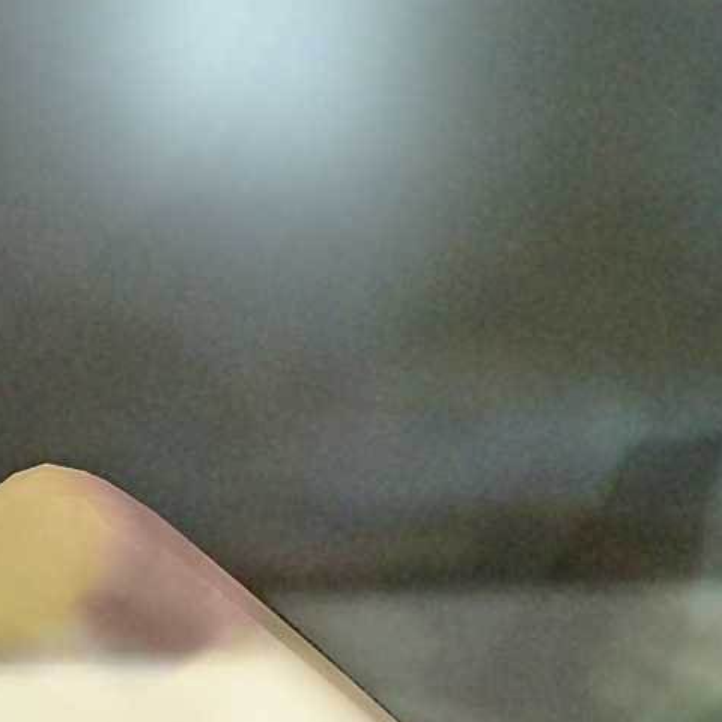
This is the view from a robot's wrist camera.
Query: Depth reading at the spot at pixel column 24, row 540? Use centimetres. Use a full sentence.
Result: The camera sees the spot at pixel column 24, row 540 at a depth of 7.5 cm.
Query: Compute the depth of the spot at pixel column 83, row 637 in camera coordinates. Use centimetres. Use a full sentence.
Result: By my estimate, the spot at pixel column 83, row 637 is 7.9 cm from the camera.
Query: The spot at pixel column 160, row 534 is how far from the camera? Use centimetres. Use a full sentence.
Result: The estimated depth of the spot at pixel column 160, row 534 from the camera is 8.1 cm.
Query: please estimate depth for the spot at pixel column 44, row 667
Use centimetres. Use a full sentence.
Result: The distance from the camera to the spot at pixel column 44, row 667 is 8.0 cm.
